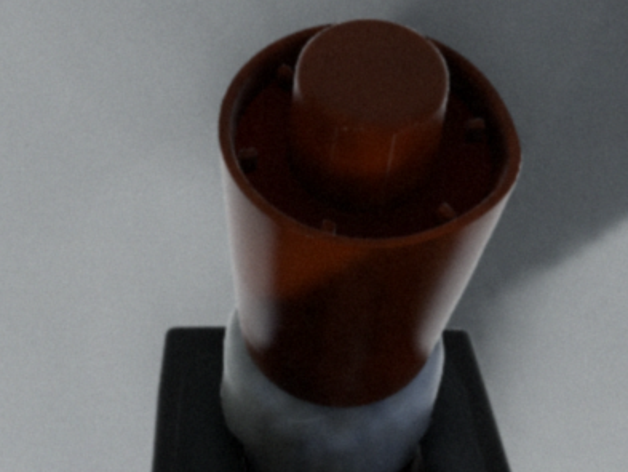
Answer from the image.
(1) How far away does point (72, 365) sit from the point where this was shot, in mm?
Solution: Approximately 160mm.
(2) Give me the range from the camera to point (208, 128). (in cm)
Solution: Approximately 13.0cm.
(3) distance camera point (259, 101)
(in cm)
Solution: Approximately 9.2cm.
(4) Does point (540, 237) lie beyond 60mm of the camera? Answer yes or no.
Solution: Yes.
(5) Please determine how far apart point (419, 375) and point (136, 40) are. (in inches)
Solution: Approximately 1.6in.
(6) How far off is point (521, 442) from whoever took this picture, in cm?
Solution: Approximately 17.6cm.
